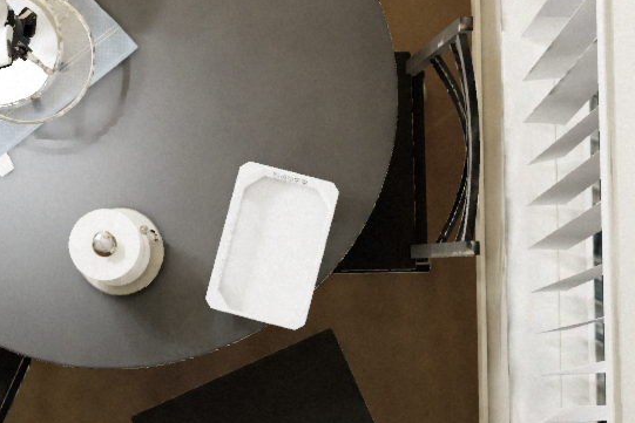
How long is the white plastic basket in actual size?
A: 2.60 m
B: 1.26 m
C: 0.61 m
D: 0.30 m
D
Tell me the width of the white plastic basket in the real world.
A: 0.19 m
B: 0.12 m
C: 0.29 m
A
How far back from the lens is the white paper towel roll?
A: 4.15 m
B: 2.11 m
A
Where along the depth axis is the white plastic basket, counting from the camera?
A: 8.96 m
B: 4.43 m
B
Please estimate how far the white plastic basket at [295, 233] lies from the black chair at [399, 211].
A: 1.24 m
B: 0.69 m
C: 2.24 m
D: 0.38 m
D
